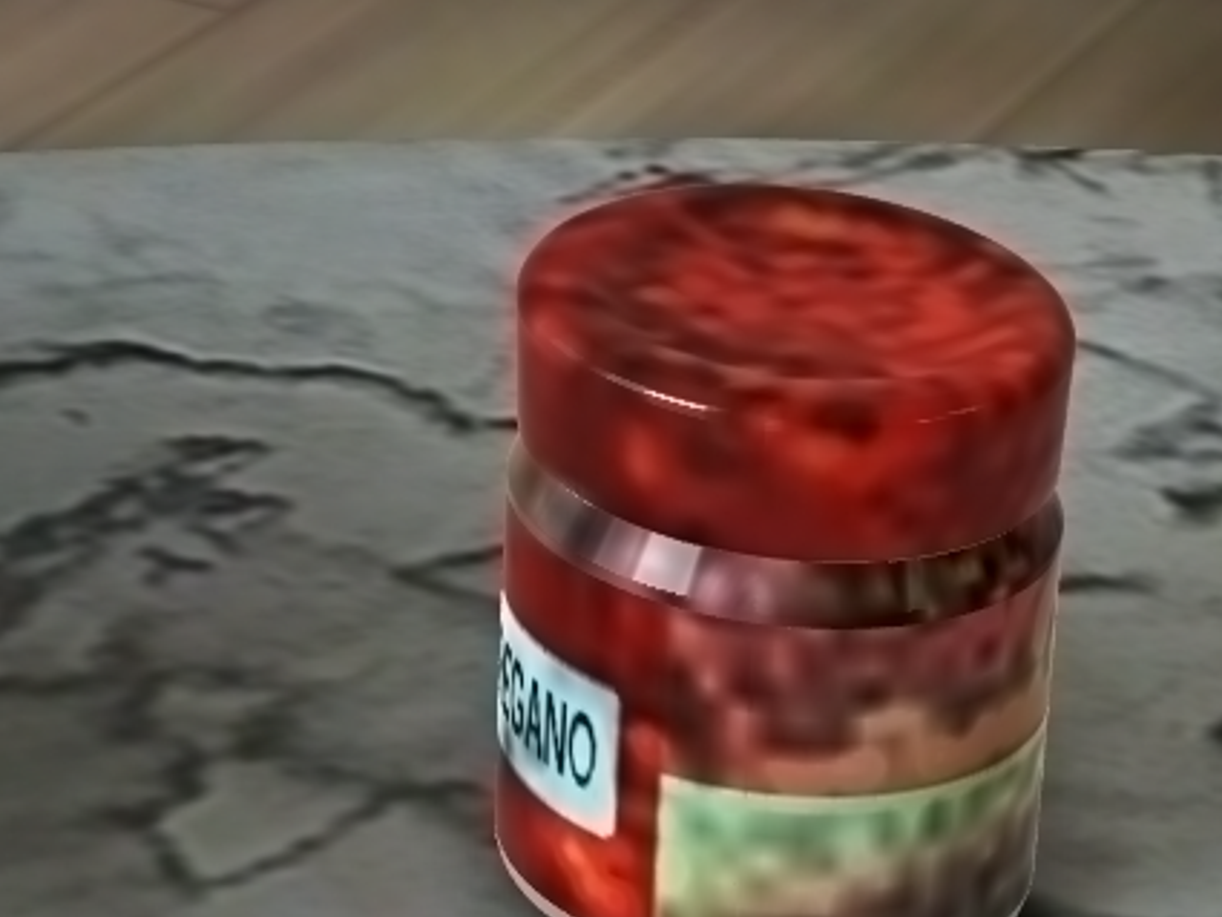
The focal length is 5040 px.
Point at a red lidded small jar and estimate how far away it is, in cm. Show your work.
Pixel: (846, 766)
Edges: (497, 699), (1043, 749)
Apparent size = sqrt((1043 - 497)^2 + (749 - 699)^2) = 548 px
Actual size: about 4.4 cm
Distance from the camera = focal length * actual size / apparent size = 5040 * 4.4 / 548 = 40.5 cm
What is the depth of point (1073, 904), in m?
0.422
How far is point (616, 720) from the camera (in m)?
0.394
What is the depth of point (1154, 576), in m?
0.475
